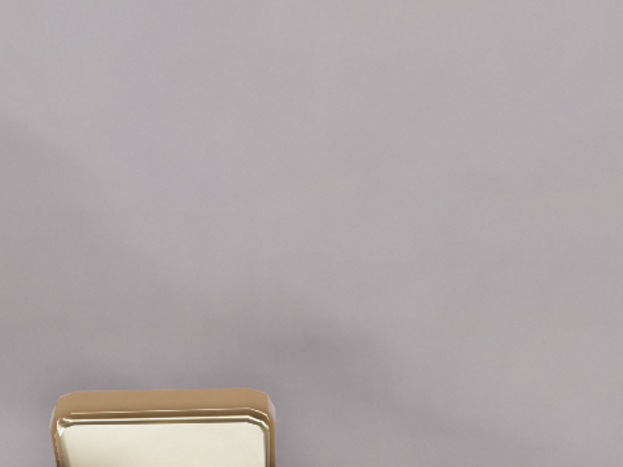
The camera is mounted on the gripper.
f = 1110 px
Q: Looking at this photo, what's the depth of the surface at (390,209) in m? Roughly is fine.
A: 0.10 m
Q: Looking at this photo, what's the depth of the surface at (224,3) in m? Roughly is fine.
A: 0.09 m
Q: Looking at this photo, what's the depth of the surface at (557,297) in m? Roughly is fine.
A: 0.11 m
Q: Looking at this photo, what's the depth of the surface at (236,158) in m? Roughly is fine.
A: 0.10 m
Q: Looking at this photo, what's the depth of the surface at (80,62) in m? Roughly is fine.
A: 0.09 m
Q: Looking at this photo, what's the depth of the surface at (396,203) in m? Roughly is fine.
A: 0.10 m
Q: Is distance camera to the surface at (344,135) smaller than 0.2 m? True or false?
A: true
